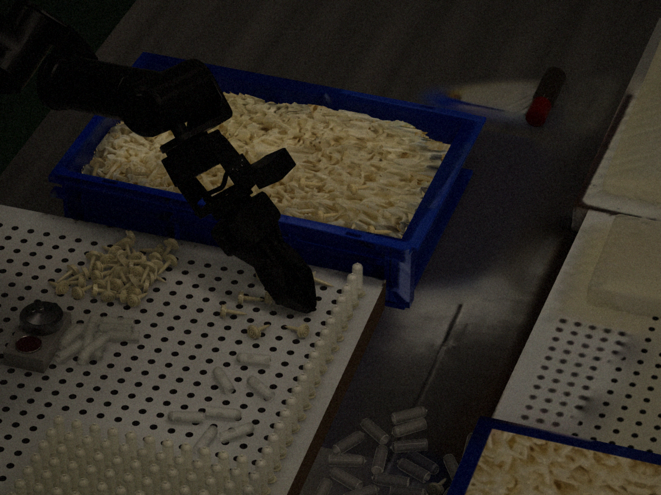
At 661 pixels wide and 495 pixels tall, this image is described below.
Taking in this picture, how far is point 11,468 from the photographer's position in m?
2.87

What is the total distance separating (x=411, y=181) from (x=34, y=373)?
0.64 metres

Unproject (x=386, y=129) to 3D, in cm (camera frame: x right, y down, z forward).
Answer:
(8.3, -17.7, 340.6)

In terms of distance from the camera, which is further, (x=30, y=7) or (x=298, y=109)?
(x=298, y=109)

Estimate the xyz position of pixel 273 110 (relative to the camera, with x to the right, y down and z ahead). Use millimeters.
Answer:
(-87, -210, 3468)

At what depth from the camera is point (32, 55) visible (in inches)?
124.00

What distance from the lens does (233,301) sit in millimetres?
3135

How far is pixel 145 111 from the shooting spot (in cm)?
300.9

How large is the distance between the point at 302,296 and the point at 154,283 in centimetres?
22.0

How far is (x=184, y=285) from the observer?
316.3 cm

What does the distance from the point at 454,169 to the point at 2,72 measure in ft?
2.18

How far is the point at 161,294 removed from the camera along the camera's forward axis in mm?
3148

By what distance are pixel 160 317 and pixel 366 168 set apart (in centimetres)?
42.2

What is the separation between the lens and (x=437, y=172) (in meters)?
3.29

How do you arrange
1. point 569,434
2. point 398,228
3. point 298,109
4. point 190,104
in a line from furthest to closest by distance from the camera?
point 298,109, point 398,228, point 190,104, point 569,434

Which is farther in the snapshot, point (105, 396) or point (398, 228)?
point (398, 228)

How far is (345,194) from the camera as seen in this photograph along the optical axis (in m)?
3.26
